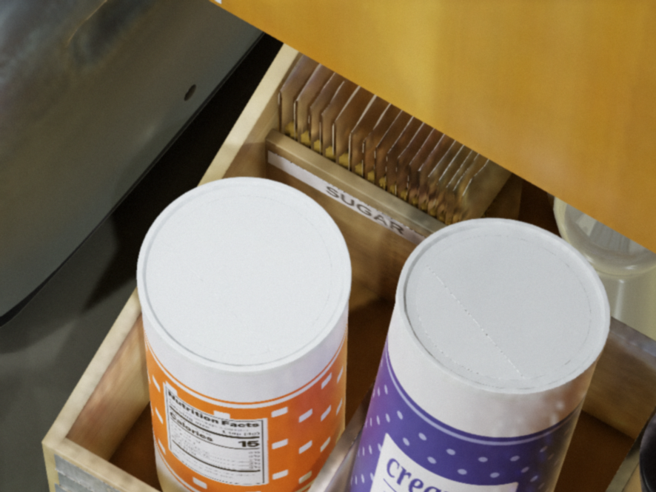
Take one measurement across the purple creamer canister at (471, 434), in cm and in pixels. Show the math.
Physical size ≈ 7.5 cm
Endpoints: (370, 399), (562, 465)
Size in the image = √((562 - 370)² + (465 - 399)²) = 203 px
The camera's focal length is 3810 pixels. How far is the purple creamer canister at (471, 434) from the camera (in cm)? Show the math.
Depth = focal length · physical size / size in the image = 3810 · 7.5 / 203 = 140.8 cm
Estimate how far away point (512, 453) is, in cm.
137.7
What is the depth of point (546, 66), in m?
1.02
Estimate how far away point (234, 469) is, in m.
1.45
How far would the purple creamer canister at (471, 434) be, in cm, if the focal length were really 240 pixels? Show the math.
Depth = focal length · physical size / size in the image = 240 · 7.5 / 203 = 8.9 cm
